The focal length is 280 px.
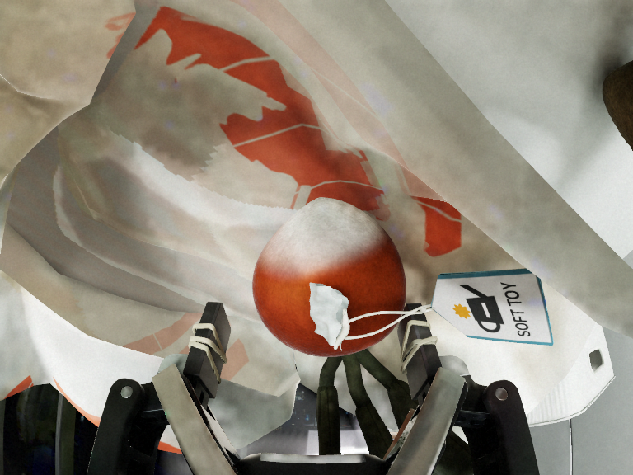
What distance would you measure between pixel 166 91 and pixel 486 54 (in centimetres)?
11.7

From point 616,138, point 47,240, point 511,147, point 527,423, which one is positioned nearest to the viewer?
point 511,147

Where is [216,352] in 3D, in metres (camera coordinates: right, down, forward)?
(-0.040, 0.046, 0.103)

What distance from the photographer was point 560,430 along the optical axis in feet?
1.44

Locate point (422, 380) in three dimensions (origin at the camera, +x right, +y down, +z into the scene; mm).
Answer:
(39, 53, 90)

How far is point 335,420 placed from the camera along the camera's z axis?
5.24 inches

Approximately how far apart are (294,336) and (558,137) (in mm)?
154

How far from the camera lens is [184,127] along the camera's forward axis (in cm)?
10.1

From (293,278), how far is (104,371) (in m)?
0.10

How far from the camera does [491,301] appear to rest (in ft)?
0.23

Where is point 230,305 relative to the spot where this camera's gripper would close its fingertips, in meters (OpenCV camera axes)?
(-0.082, 0.037, 0.129)

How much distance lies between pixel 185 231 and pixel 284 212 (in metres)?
0.07

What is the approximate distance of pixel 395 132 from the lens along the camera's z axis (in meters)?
0.04

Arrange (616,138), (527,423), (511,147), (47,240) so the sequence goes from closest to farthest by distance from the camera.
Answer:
(511,147) → (527,423) → (616,138) → (47,240)

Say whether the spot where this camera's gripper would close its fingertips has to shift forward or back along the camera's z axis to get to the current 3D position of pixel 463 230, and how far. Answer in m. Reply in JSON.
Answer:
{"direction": "back", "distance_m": 0.039}

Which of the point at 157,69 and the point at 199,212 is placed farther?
the point at 199,212

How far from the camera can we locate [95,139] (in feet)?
0.32

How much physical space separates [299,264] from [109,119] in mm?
103

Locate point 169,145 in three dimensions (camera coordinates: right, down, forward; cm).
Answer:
(-6.5, -4.0, 10.9)

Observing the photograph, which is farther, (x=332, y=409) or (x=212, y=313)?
(x=332, y=409)

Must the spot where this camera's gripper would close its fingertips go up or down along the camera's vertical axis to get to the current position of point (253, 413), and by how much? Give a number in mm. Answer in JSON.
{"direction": "down", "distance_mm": 71}

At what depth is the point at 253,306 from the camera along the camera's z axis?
250 millimetres

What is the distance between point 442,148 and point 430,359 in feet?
0.29

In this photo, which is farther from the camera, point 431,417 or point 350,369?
point 350,369

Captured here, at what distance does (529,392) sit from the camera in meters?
0.12

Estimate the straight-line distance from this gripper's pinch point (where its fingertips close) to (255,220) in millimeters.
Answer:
54

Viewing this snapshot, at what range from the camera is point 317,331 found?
3.99 inches
